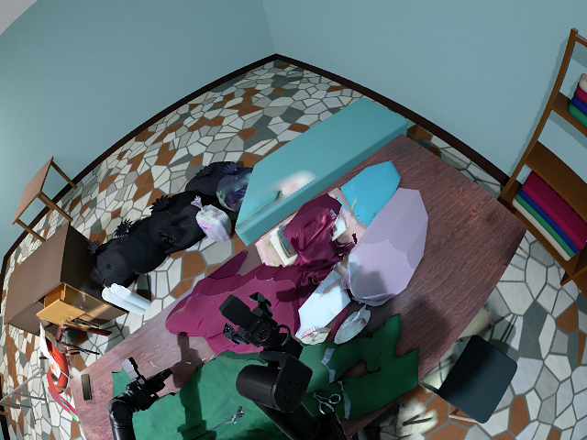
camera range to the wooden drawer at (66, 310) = 118.1 cm
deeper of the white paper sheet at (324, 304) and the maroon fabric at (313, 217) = the maroon fabric
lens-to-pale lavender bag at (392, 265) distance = 83.2 cm
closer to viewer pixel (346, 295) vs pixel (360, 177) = pixel (346, 295)
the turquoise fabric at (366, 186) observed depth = 112.6 cm
